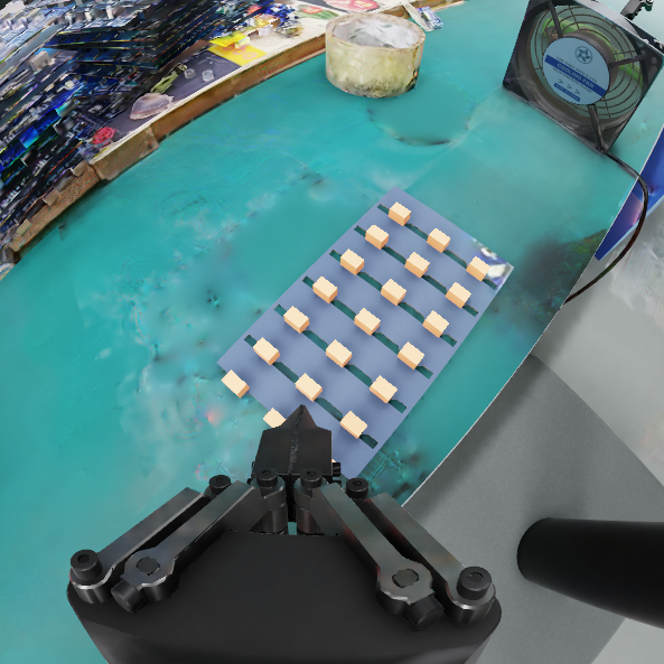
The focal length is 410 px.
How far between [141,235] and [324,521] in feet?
0.760

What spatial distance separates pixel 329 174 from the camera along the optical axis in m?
0.272

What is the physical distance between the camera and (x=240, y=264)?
0.244 meters

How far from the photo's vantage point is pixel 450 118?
0.299 meters

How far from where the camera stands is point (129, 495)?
0.193 meters

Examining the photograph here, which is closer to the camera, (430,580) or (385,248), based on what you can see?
(430,580)

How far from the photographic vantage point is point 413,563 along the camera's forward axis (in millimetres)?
73

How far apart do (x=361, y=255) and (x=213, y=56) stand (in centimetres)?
24.2

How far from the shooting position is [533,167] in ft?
0.923

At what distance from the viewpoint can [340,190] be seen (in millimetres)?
266

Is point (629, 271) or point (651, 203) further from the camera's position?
point (629, 271)

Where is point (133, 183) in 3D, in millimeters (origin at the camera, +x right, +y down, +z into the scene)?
(-150, -113, 272)

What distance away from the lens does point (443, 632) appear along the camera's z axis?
6.2cm

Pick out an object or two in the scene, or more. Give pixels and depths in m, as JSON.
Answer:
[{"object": "black square fan", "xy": [597, 72], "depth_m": 0.240}, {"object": "blue board panel", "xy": [338, 333], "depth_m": 0.226}, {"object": "round container", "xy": [366, 59], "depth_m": 0.273}]

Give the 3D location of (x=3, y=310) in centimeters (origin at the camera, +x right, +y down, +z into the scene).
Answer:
(-24.0, -1.5, 23.3)

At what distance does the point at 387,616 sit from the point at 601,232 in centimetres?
30.4

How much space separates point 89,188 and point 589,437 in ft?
2.839

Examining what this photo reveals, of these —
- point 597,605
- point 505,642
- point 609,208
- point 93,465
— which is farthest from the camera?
point 505,642
